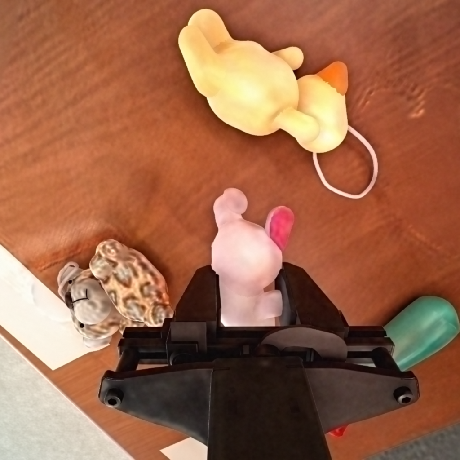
<question>Estimate how much forward motion is left before the fingertips come level with the leopard plush toy near (104, 297). No need to be exact.</question>
<answer>The leopard plush toy near (104, 297): 0.01 m.</answer>
<question>Distance and direction, both horizontal and vertical, from the gripper's aim to the leopard plush toy near (104, 297)? No need to be exact.</question>
<answer>The offset is 0.08 m to the left and 0.02 m down.</answer>
<question>What left/right and up/down correction puts the yellow toy near (238, 79) dead ahead of the jaws? No need to be exact.</question>
<answer>Shift 0.01 m to the left and 0.09 m up.</answer>
